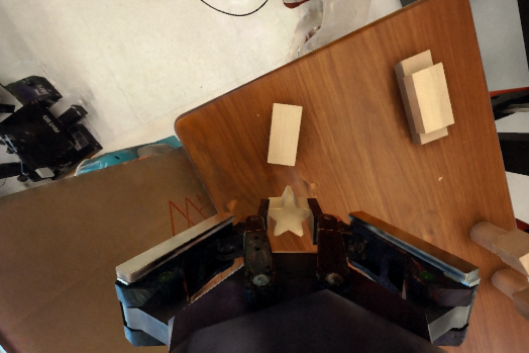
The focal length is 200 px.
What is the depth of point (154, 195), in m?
0.206
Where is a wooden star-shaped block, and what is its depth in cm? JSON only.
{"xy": [284, 210], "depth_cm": 15.1}
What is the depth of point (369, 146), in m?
0.235
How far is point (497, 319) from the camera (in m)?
0.284
